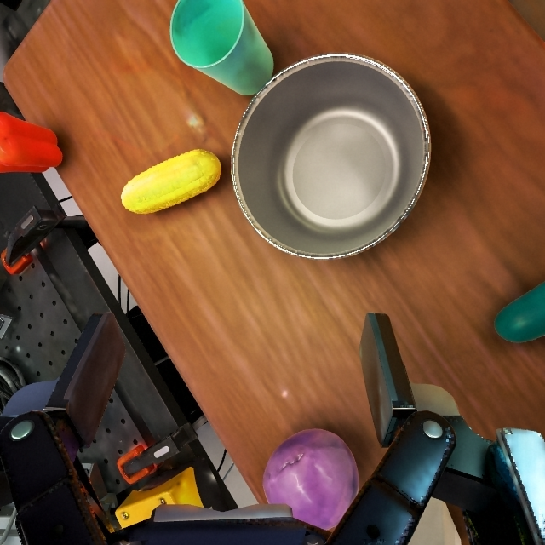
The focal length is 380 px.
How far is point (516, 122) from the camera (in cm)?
23.3
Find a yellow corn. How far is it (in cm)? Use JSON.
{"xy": [174, 183], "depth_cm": 28.4}
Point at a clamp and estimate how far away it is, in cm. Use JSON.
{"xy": [20, 244], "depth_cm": 40.6}
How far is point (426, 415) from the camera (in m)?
0.096
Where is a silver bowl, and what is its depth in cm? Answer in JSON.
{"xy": [352, 128], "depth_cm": 26.4}
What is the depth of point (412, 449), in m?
0.089
